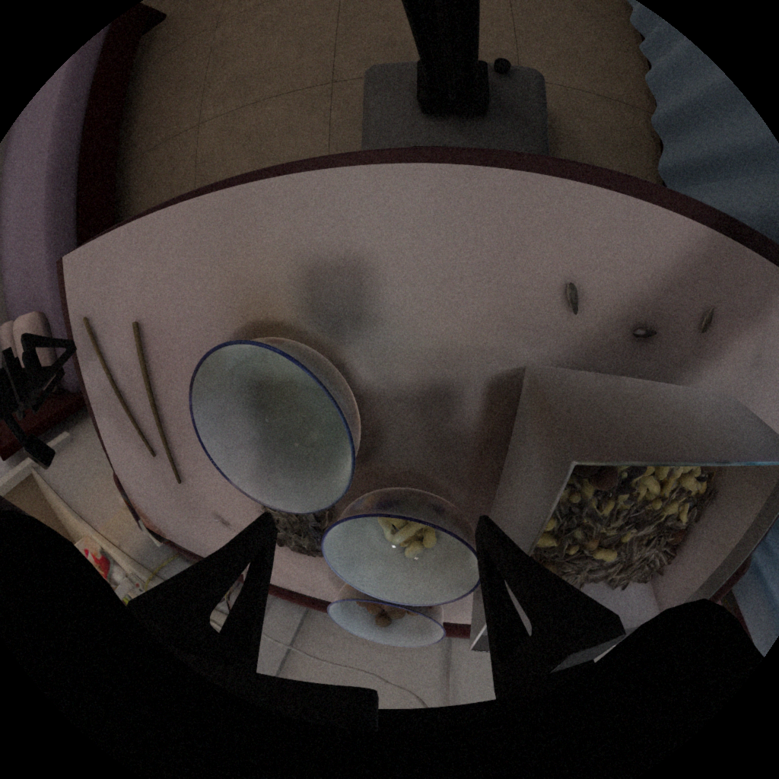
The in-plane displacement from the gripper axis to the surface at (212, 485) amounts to 8.9 inches left and 6.5 inches down.
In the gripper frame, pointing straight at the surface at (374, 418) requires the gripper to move down.
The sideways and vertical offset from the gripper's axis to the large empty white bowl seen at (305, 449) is 2.6 inches left and 2.2 inches down.
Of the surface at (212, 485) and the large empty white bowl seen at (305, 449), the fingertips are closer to the large empty white bowl seen at (305, 449).
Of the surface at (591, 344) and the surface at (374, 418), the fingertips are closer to the surface at (374, 418).
